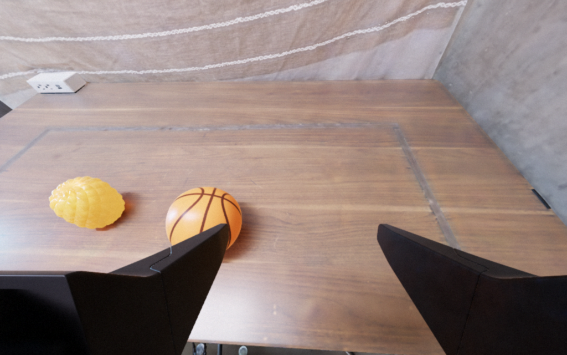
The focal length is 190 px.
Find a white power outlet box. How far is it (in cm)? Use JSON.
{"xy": [47, 80], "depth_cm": 65.4}
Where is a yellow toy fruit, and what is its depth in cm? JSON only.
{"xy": [71, 199], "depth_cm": 31.0}
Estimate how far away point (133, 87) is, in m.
0.70
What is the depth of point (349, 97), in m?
0.62
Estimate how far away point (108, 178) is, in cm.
44.9
